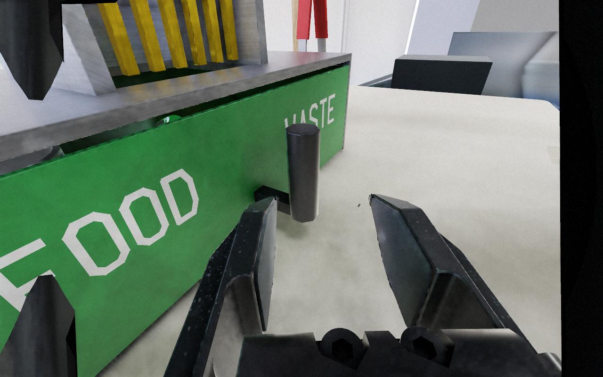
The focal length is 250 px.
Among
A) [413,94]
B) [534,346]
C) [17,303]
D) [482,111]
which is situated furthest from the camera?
[413,94]

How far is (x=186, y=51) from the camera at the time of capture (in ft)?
0.647

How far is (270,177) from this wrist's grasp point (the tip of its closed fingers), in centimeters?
6.6

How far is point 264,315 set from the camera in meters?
0.069

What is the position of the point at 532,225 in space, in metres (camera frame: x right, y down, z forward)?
(0.162, 0.026, 0.172)

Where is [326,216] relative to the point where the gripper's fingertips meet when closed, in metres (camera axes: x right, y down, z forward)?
(0.009, 0.016, 0.074)

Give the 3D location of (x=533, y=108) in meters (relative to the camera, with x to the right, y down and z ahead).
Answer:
(0.385, -0.133, 0.408)

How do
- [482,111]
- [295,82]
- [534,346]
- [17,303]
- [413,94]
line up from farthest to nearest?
[413,94], [482,111], [295,82], [534,346], [17,303]

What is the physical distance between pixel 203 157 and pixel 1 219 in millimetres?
65

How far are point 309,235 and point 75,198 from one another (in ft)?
0.402

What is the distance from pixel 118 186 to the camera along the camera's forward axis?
0.284 ft

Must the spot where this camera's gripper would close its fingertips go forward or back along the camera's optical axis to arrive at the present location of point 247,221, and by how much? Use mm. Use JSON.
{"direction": "back", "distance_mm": 35}

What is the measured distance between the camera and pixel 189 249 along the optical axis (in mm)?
123

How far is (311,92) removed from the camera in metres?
0.185

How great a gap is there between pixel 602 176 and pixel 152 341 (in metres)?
0.148

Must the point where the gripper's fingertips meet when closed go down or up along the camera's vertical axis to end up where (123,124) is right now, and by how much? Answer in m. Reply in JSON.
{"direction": "up", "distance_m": 0.027}

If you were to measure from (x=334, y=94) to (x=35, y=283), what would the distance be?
23.1 centimetres

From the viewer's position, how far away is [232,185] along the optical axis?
0.137 metres

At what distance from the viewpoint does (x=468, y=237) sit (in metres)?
0.164

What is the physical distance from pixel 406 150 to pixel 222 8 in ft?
0.733

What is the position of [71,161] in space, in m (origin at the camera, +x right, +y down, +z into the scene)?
(-0.069, -0.008, 0.073)

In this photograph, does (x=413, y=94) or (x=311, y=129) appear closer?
(x=311, y=129)

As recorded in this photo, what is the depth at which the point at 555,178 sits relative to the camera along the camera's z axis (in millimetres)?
224

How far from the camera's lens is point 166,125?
0.096m

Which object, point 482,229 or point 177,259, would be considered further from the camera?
point 482,229

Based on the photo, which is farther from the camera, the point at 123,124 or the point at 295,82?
the point at 295,82

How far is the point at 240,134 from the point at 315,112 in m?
0.086
